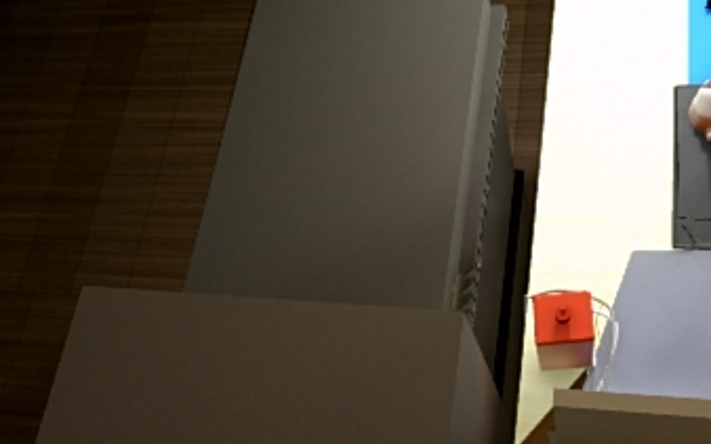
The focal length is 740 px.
Guess how far the red tin near column 564, row 320 is from the lens.
31.9 inches
Under 20 inches from the camera, the surface at column 97, row 405?
no
What's the range from the camera to the surface at column 268, row 346?
30.2 inches
Please tell me the depth of the surface at column 522, row 32 as seen from the camera.
81.3 inches
